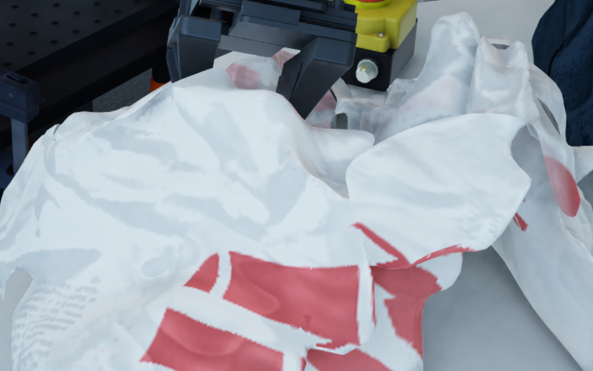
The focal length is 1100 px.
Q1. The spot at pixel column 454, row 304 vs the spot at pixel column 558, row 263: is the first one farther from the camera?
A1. yes

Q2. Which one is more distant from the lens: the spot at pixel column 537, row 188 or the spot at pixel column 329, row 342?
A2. the spot at pixel column 537, row 188

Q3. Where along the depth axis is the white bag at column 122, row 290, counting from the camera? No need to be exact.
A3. roughly 21 in

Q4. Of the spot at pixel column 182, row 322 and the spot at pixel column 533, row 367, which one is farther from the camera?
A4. the spot at pixel column 533, row 367

